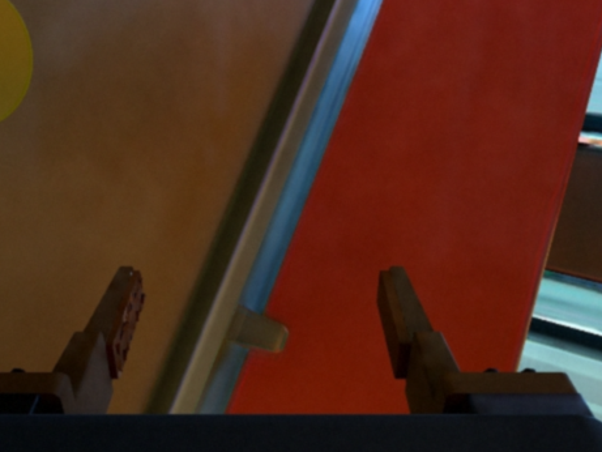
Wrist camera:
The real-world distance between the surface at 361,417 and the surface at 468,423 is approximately 0.02 meters.
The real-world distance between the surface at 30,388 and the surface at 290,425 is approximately 0.05 meters.
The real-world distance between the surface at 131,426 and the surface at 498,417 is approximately 0.07 meters.
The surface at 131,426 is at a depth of 0.11 meters.
